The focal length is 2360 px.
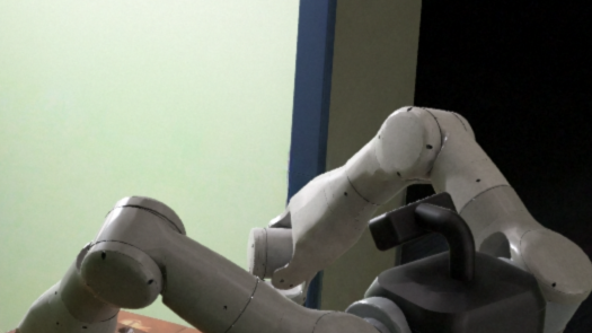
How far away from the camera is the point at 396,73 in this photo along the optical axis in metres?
4.760

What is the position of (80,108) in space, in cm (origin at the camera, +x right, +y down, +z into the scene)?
(-45.3, -12.1, 496.3)

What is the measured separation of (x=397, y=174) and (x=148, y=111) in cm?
164.1

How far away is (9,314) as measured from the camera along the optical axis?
5.245 m

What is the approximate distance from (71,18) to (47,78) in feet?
0.516

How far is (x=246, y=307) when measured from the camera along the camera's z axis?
111.40 inches

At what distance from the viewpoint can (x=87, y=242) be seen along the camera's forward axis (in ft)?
16.591

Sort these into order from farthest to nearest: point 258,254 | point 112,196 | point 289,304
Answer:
point 112,196
point 258,254
point 289,304

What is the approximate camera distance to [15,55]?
502.3 centimetres

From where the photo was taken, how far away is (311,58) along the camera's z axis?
180.24 inches

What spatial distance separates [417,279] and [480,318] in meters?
0.100

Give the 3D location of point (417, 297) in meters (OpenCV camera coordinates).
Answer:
(0.151, 0.162, 2.928)

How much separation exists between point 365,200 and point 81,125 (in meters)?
1.627

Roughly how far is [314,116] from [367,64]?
166 mm

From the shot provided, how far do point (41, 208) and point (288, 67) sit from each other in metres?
0.767

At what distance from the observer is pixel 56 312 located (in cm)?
294.7

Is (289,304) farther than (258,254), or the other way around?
(258,254)

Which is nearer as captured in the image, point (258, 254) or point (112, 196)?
point (258, 254)

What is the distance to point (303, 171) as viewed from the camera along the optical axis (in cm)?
466.5

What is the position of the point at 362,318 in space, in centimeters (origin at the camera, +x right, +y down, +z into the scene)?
(8.2, 18.7, 289.4)

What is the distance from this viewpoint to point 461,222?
295.9cm

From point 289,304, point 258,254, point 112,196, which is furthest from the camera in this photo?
point 112,196
